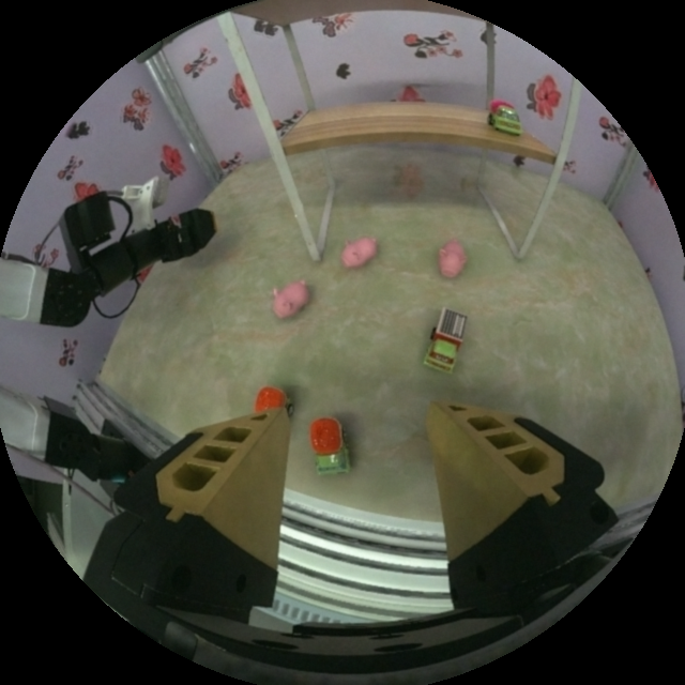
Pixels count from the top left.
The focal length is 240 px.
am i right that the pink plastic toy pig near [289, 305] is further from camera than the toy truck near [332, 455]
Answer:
Yep.
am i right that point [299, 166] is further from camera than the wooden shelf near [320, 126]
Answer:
Yep.
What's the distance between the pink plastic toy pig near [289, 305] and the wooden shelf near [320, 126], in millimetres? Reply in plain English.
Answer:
Taking depth into account, the pink plastic toy pig near [289, 305] and the wooden shelf near [320, 126] are 205 mm apart.
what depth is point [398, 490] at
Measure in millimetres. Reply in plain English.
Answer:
The distance from the camera to point [398, 490] is 183 mm.
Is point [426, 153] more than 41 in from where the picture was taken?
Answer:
Nope.
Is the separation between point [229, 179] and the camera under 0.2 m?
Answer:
Nope.
